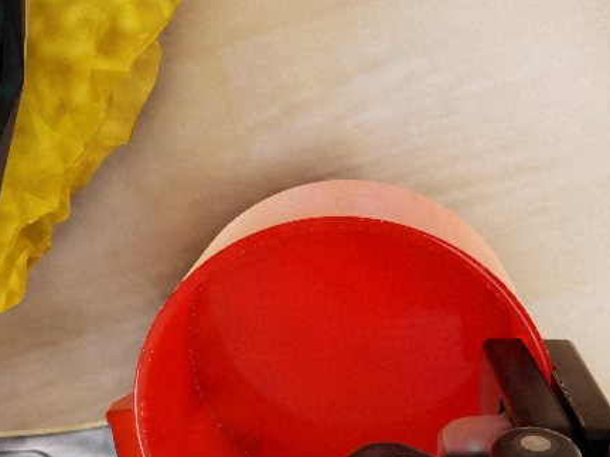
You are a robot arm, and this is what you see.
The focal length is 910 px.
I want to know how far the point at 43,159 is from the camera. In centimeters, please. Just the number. 14.4
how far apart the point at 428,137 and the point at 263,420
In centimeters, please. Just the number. 7.2
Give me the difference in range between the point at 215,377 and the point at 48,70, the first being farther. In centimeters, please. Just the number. 4.7
